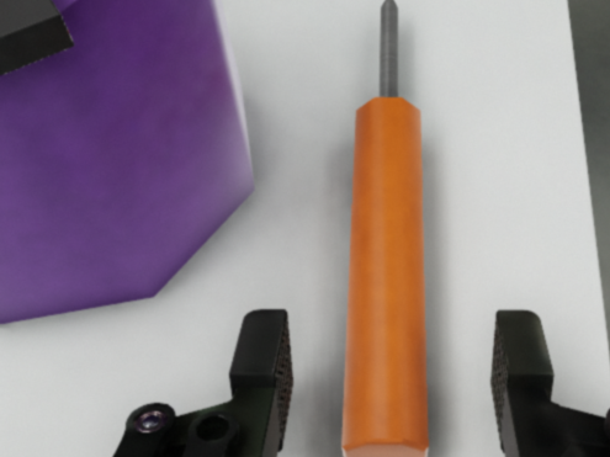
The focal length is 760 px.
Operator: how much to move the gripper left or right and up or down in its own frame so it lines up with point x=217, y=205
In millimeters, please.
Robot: left: 40 mm, up: 10 mm
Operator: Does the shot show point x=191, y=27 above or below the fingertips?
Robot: above
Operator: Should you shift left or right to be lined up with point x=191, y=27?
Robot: left
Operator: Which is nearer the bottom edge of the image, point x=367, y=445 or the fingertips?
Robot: point x=367, y=445
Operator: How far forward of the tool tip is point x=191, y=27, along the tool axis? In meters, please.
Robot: around 0.026 m
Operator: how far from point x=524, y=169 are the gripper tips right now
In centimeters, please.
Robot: around 7.0 cm
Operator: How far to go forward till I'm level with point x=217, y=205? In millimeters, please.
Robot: around 42 mm
